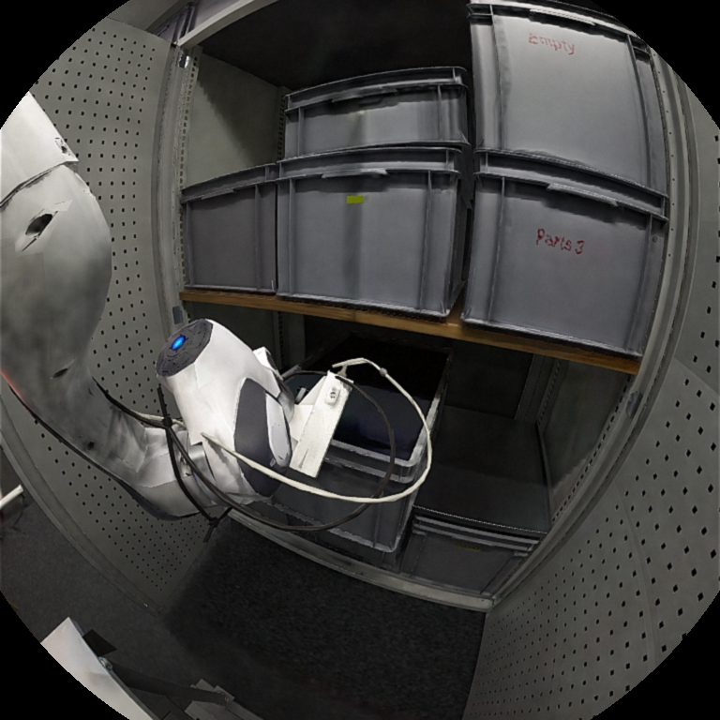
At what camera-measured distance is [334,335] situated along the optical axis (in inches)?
53.60

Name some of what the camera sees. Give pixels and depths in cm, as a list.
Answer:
- large grey bin [531,109]: 31.7 cm

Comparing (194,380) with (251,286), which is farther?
(251,286)

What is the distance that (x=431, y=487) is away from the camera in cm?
80.9

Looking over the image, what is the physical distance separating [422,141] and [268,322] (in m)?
1.085

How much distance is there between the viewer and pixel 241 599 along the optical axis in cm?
83.2

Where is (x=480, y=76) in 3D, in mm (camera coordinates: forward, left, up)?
(322, -217, 511)

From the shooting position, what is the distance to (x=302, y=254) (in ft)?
1.972

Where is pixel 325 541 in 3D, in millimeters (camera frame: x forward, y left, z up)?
(1049, 141, -746)

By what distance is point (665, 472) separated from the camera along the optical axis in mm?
251

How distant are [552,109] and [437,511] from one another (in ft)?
3.170

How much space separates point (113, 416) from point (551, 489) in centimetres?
110.1

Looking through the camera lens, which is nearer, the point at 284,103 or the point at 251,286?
the point at 251,286

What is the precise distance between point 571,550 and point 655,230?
688mm

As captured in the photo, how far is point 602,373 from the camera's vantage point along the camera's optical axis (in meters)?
0.615

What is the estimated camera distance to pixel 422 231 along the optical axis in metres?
0.490

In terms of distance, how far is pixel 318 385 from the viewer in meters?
0.385

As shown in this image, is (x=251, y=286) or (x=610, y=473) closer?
(x=610, y=473)
